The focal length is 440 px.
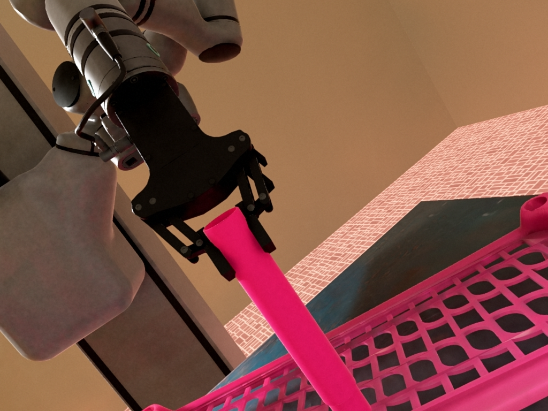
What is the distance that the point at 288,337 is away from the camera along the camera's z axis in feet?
0.900

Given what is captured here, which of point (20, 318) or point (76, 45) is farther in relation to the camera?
point (20, 318)

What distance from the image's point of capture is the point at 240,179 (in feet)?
0.918

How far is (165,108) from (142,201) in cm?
7.0

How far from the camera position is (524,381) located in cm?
31.2

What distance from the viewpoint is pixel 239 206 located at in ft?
0.892

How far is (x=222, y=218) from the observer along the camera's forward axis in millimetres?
280

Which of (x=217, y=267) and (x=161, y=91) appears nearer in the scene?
(x=217, y=267)

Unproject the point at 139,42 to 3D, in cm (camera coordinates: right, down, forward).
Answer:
(-9.9, -12.0, 32.4)

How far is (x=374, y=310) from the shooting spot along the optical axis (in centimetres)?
56.2

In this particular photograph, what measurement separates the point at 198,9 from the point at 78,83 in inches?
9.10

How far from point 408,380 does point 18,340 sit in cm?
59.2

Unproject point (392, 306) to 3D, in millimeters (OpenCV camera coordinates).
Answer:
(145, 124, 540)

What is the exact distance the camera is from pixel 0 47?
812 millimetres

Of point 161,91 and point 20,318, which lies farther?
point 20,318

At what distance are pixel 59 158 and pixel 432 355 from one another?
1.912 feet

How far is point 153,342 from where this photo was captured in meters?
0.896
